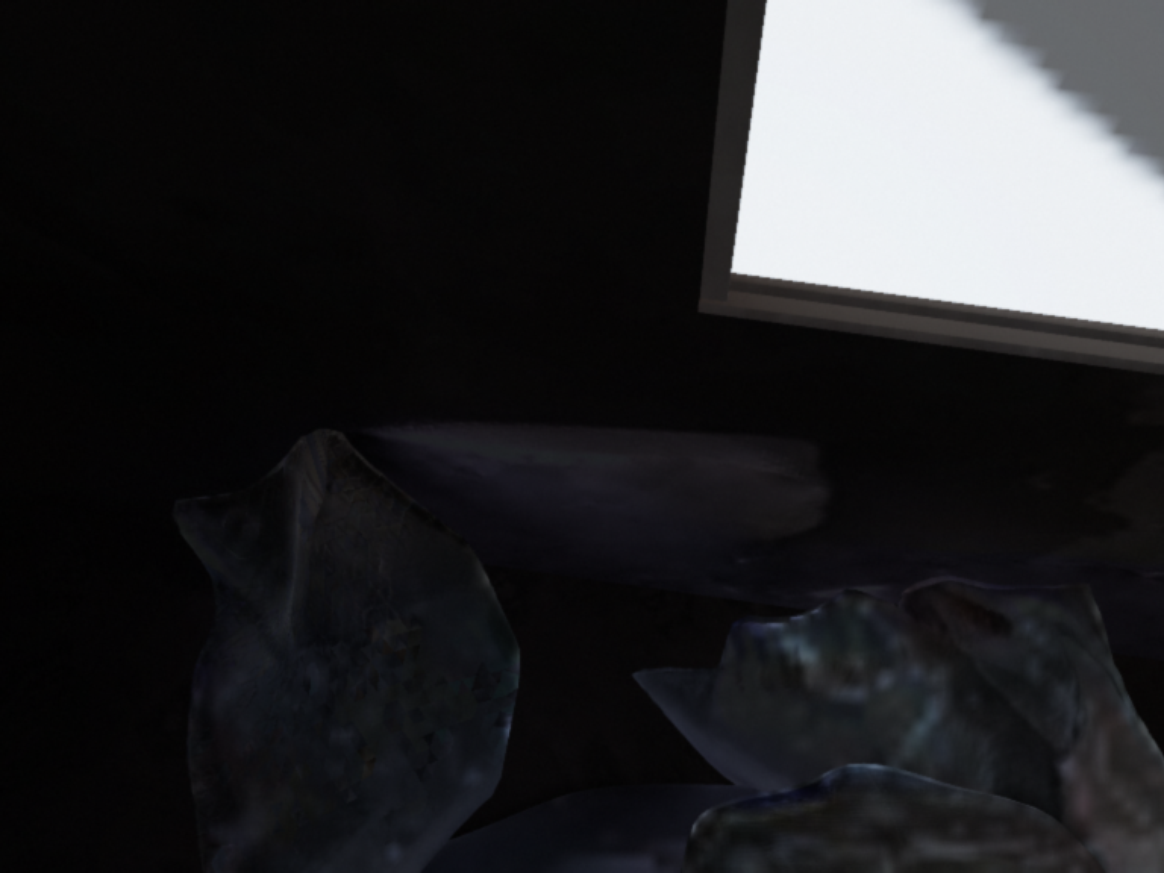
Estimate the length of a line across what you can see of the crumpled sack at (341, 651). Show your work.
Actual span ≈ 15.1 cm
Edges: (197, 661), (516, 641)
Apparent span = √((516 - 197)² + (661 - 641)²) = 320 px
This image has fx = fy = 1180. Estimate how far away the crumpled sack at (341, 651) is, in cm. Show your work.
Distance = focal length · actual span / apparent span = 1180 · 15.1 / 320 = 55.7 cm
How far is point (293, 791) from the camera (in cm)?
54.0
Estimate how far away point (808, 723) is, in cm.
55.6
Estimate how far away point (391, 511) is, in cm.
61.6
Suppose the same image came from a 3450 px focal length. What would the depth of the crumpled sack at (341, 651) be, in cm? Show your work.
Distance = focal length · actual span / apparent span = 3450 · 15.1 / 320 = 162.8 cm
